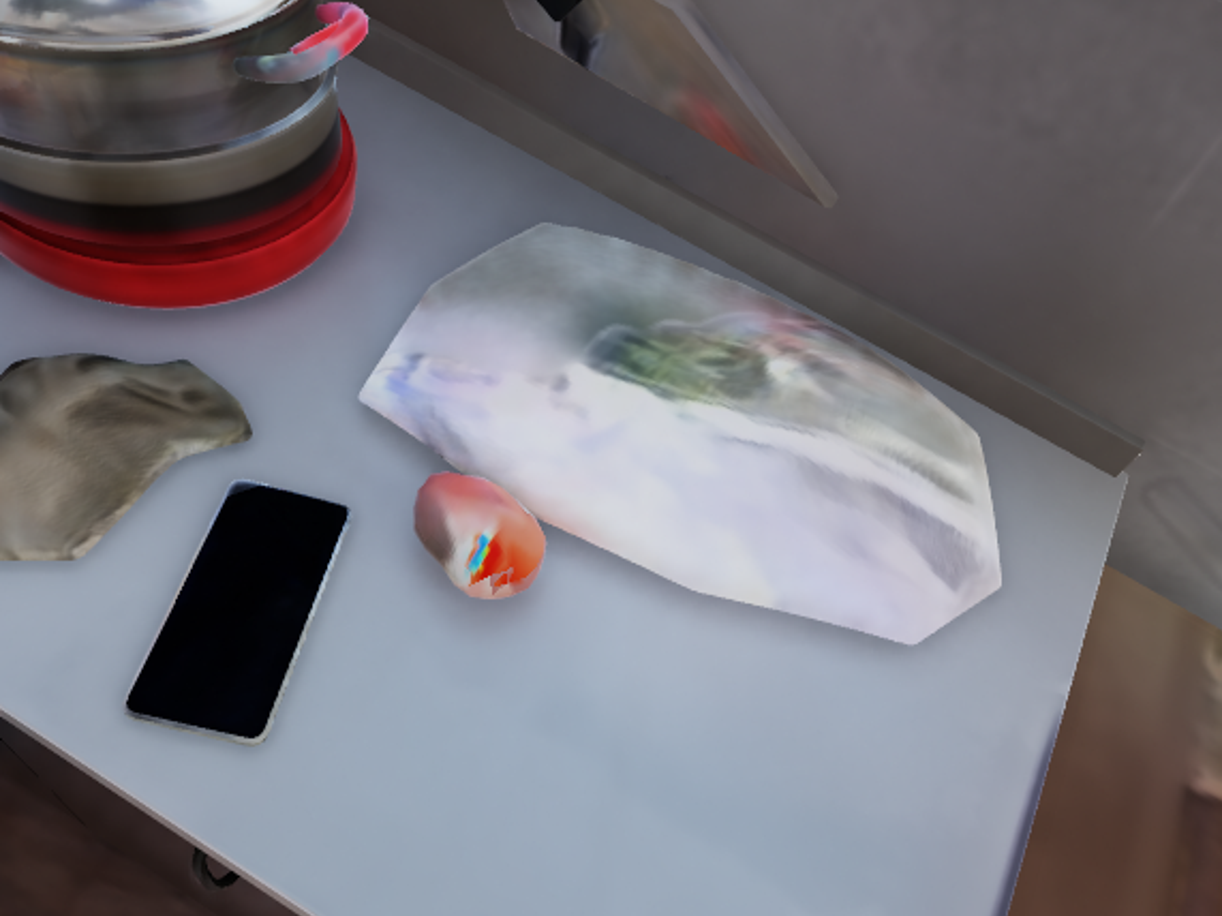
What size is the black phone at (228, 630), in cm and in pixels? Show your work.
Real size: about 15.8 cm
Edge pixels: (189, 733), (284, 488)
Size in the image = sqrt((284 - 189)^2 + (733 - 488)^2) = 263 px
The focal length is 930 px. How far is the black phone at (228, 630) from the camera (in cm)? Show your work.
Depth = focal length * real size / size in the image = 930 * 15.8 / 263 = 55.9 cm
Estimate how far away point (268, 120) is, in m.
0.587
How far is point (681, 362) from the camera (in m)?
0.642
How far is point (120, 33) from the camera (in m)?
0.494
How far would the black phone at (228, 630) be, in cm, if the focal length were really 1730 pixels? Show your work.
Depth = focal length * real size / size in the image = 1730 * 15.8 / 263 = 103.9 cm
